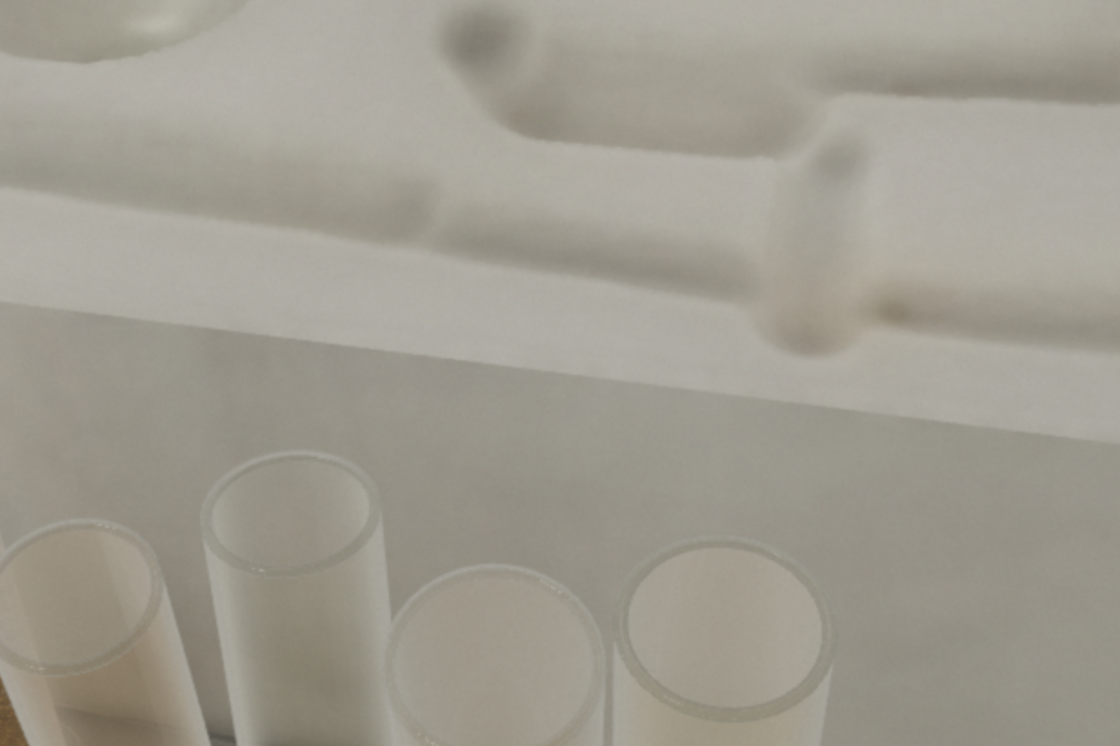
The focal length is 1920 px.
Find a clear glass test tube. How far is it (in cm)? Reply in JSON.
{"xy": [735, 721], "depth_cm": 25.7}
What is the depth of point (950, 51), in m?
0.393
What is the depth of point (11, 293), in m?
0.363
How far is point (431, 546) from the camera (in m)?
0.388
